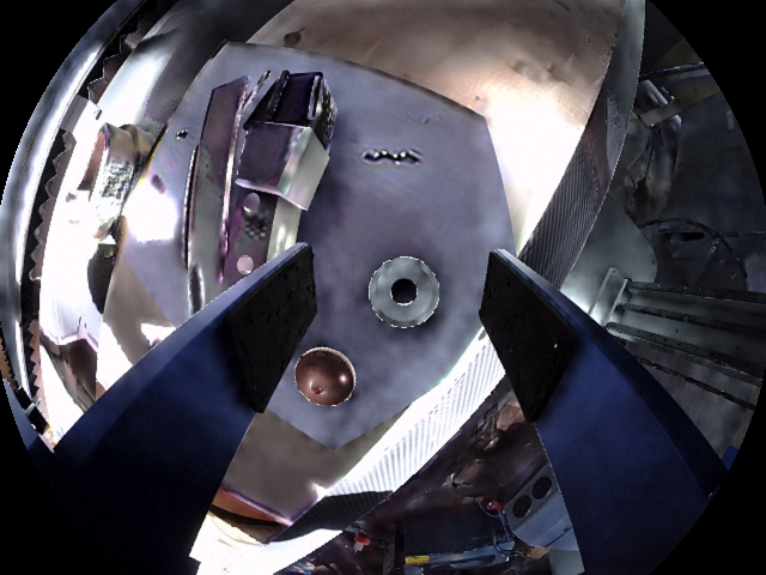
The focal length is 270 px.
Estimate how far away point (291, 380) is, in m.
0.113
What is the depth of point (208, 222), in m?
0.106
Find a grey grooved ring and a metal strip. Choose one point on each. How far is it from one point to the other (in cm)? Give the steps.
Grey grooved ring: pixel (418, 273), depth: about 9.5 cm
Metal strip: pixel (206, 175), depth: about 10.5 cm
Offset in the image plane: about 11.1 cm
Depth offset = 10.5 - 9.5 = 1.0 cm
Straight-line distance = sqrt(offset in the image plane^2 + depth offset^2) = sqrt(11.1^2 + 1.0^2) = 11.1 cm
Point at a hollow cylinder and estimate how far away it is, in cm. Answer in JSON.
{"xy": [96, 218], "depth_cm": 9.8}
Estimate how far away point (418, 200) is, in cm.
10.4
